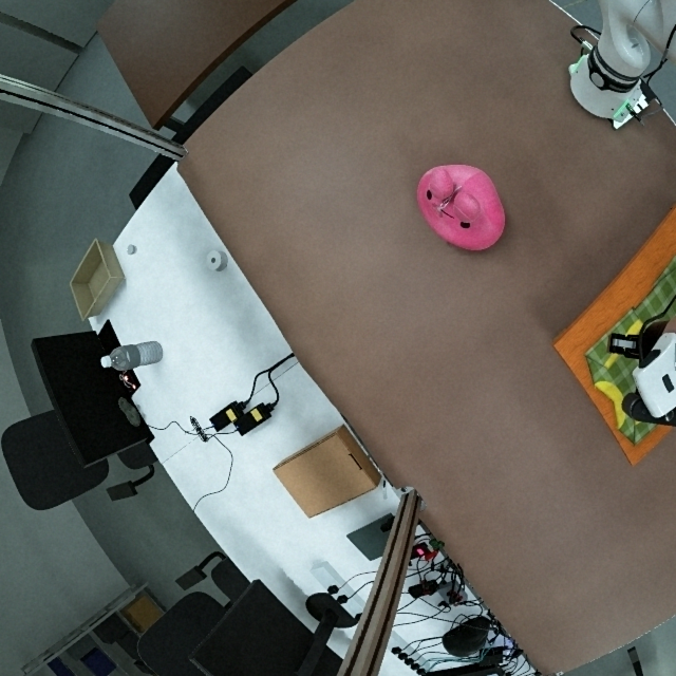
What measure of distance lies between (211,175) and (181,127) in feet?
1.444

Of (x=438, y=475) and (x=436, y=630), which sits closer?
(x=438, y=475)

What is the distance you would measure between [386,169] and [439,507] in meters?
0.830

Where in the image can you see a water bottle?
[130, 358]

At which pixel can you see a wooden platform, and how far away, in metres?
(602, 311), 0.522 metres

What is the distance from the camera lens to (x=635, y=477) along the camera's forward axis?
0.593m

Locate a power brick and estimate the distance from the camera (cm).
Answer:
(248,420), 88.2 cm

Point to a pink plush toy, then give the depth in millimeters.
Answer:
(457, 212), 530 millimeters

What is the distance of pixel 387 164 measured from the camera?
71.7 cm

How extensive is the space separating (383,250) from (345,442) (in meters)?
0.448

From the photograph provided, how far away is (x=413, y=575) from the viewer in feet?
2.576

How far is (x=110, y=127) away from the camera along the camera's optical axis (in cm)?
61.4

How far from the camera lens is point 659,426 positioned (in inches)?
19.28

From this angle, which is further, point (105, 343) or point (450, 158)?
point (105, 343)

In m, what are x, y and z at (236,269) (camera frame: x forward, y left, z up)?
(0.877, 0.272, 0.182)

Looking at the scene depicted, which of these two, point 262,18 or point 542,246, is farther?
point 262,18

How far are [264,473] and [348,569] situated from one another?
0.400m

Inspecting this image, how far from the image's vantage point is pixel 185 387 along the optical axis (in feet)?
3.225

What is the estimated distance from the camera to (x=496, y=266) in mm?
672

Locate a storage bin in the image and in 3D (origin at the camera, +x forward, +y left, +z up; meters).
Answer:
(95, 292), at (1.095, 0.943, 0.179)

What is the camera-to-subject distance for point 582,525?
648mm

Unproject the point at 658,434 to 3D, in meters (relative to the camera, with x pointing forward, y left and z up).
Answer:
(0.491, -0.696, -0.210)

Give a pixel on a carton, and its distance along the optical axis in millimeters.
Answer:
(330,472), 789 millimeters
